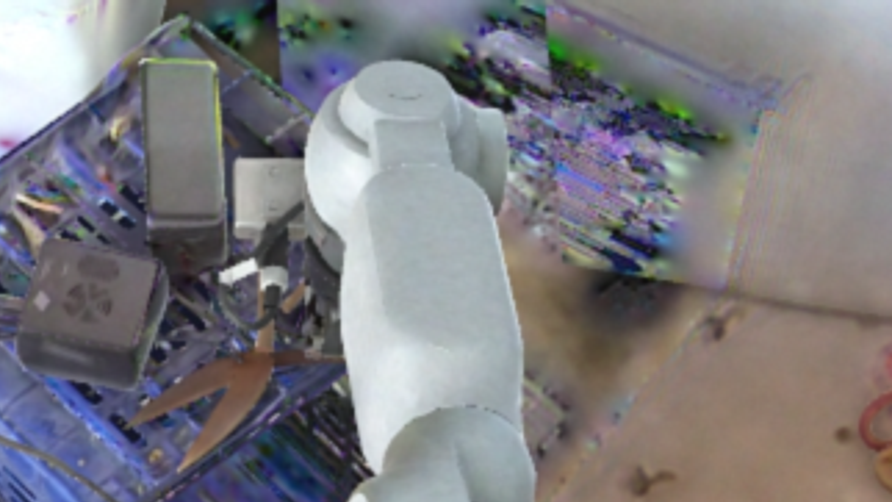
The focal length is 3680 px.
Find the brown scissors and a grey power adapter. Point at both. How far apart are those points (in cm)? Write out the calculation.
Brown scissors: at (206, 378), depth ≈ 228.4 cm
Grey power adapter: at (65, 325), depth ≈ 226.2 cm
Difference across the image ≈ 9.2 cm
Depth difference = 228.4 - 226.2 = 2.2 cm
Total distance = √(difference across the image² + depth difference²) = √(9.2² + 2.2²) = 9.5 cm
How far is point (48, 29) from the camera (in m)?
2.70
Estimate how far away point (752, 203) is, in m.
2.77
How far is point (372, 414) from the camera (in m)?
1.80
